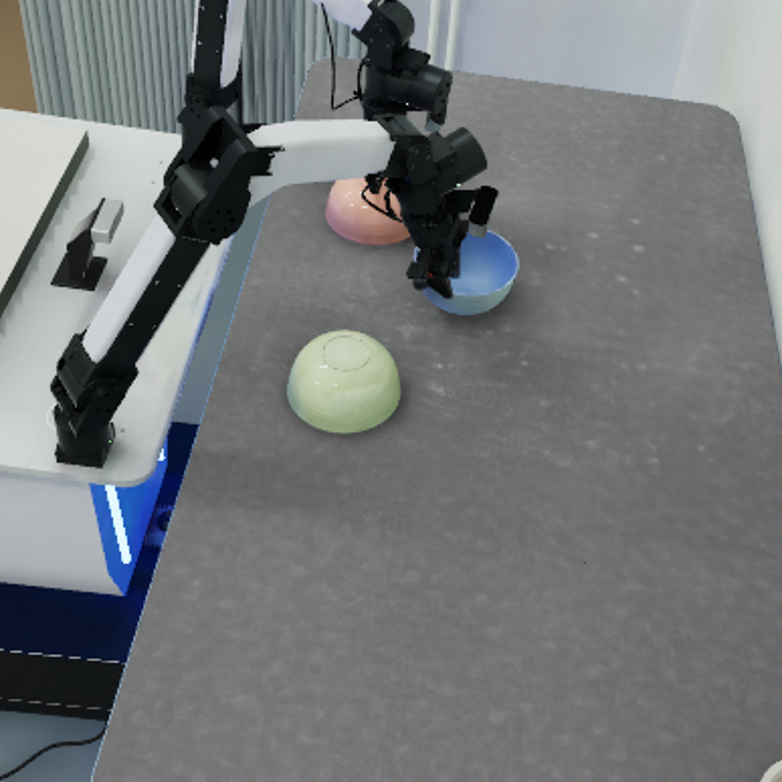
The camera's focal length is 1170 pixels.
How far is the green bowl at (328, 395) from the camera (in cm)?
148.9
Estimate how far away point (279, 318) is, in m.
1.62
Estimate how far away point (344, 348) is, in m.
1.49
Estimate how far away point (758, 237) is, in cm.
189.4
